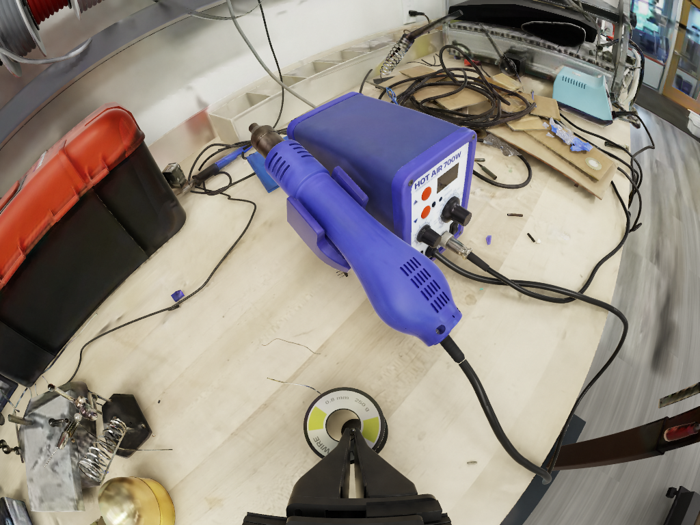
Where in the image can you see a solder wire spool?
[325, 416]

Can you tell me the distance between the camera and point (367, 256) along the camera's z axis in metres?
0.193

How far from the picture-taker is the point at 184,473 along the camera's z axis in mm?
210

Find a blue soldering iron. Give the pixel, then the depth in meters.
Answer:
(214, 165), 0.482 meters

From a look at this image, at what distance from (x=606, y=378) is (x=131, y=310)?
62.93 inches

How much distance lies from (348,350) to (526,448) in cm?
18.5

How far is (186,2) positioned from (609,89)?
2.973ft

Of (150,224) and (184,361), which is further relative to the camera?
(150,224)

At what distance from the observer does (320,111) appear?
0.274m

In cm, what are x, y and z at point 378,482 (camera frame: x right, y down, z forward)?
(1.2, 9.6, 10.6)

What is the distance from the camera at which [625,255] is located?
1229 millimetres

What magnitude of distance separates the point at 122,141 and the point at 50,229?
14.9 cm

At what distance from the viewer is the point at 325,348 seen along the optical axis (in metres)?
0.275

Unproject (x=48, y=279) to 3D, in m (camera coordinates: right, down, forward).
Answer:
(-0.414, 0.024, 0.266)

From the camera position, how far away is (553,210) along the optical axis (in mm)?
329

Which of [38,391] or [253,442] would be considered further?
[38,391]

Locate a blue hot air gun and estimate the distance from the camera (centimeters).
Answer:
(426, 304), 18.1 centimeters

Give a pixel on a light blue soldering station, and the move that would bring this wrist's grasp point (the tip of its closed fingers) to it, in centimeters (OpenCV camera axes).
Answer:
(576, 85), offset (46.2, -47.5, 24.5)

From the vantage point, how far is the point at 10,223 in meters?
0.197

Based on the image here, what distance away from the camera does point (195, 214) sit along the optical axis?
0.433 m
